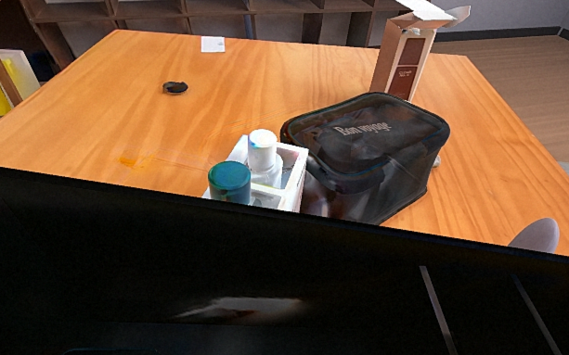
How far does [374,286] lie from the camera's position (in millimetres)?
107

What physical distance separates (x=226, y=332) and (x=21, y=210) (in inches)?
3.17

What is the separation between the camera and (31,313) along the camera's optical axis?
90 mm

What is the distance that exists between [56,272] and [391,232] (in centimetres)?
10.1

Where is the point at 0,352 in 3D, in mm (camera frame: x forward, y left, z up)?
(80, 70, -43)

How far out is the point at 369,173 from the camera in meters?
0.285

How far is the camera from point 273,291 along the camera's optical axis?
11.0 cm

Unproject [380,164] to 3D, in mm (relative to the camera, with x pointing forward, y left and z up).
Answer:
(295, -86, 11)

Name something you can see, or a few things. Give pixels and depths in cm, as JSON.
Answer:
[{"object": "brown cardboard box", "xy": [394, 58], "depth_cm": 49.0}]

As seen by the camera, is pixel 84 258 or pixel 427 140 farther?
pixel 427 140

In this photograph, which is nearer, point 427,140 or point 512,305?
point 512,305

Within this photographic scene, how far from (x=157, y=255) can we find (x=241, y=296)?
0.109 ft

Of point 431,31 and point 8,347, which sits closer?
point 8,347

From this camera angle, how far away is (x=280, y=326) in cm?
12.8

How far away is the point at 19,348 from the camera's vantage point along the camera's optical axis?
0.086 meters

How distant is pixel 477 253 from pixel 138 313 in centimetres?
11.7

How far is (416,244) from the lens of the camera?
3.60 inches

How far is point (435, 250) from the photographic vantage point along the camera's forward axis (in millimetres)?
94
